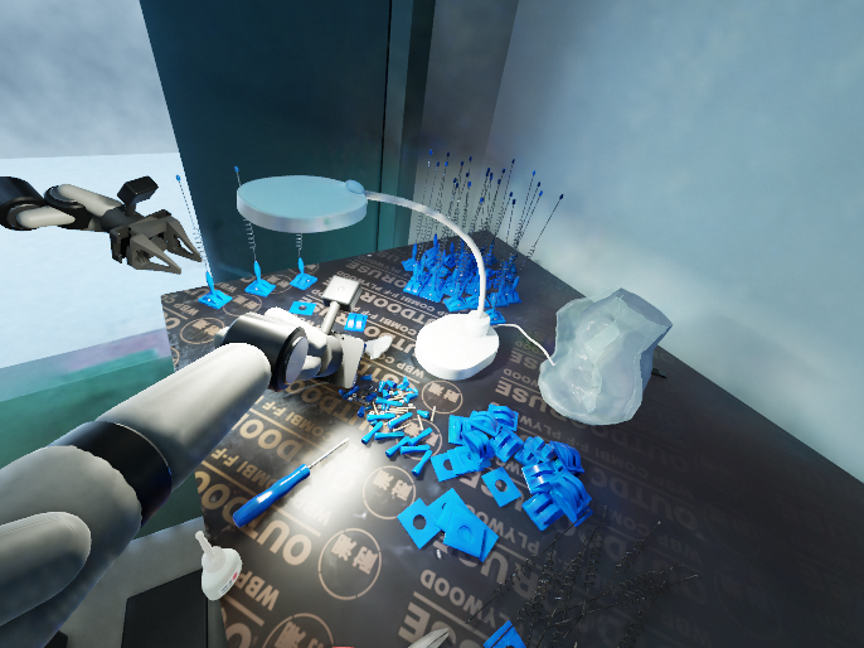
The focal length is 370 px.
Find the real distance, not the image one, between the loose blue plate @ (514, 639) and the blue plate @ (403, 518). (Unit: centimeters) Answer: My estimate is 15.0 cm.
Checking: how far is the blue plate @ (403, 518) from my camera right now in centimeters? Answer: Its depth is about 42.1 cm.
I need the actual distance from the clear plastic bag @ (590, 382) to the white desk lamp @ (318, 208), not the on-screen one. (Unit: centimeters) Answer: Somewhere around 49.2 cm.
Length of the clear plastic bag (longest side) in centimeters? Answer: It comes to about 22.0 cm.
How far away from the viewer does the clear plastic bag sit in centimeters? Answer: Maybe 59.9 cm.
